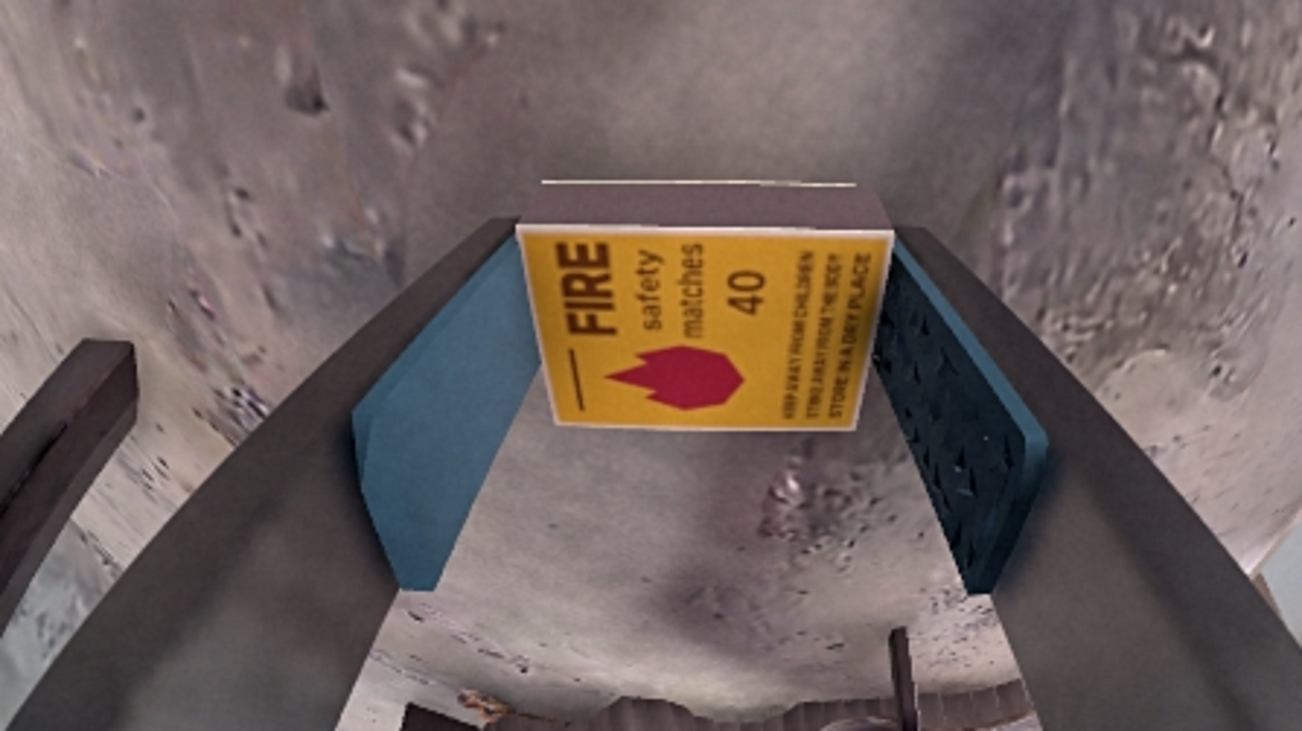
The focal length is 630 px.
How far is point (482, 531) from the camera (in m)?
0.176
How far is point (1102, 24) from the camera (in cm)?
9.4
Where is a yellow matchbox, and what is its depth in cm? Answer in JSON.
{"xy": [636, 266], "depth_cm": 8.0}
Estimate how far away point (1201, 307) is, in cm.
13.1
